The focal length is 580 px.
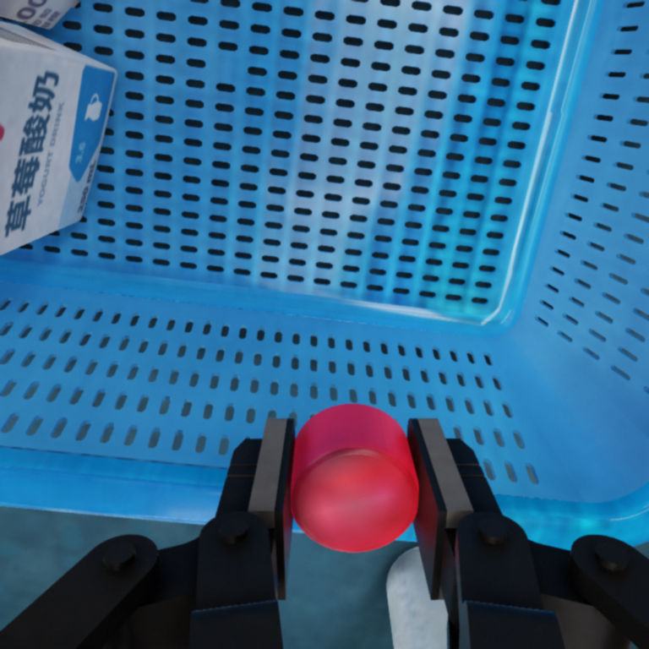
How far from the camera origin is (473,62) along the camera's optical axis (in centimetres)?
22.6

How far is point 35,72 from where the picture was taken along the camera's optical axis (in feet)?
0.548

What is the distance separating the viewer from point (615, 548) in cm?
9.6

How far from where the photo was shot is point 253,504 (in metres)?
0.110

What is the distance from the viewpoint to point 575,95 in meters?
0.226

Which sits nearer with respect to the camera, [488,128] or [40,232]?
[40,232]

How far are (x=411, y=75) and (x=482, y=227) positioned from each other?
0.228 ft

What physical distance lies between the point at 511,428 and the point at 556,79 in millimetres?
138

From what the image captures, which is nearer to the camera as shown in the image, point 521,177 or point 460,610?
point 460,610

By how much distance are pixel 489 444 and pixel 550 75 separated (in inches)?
5.75

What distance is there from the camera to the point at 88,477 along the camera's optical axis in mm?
174

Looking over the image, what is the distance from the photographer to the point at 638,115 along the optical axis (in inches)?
7.84

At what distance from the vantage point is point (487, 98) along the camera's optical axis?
0.230 m

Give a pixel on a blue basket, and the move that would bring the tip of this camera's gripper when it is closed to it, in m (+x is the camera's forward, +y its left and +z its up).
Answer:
(578,440), offset (0.067, -0.085, -0.008)

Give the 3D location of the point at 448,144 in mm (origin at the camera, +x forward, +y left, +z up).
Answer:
(237, -51, 74)

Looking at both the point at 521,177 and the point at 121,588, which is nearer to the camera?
the point at 121,588

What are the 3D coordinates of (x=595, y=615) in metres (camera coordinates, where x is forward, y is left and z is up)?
(0.093, -0.044, -0.047)

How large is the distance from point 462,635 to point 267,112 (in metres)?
0.203
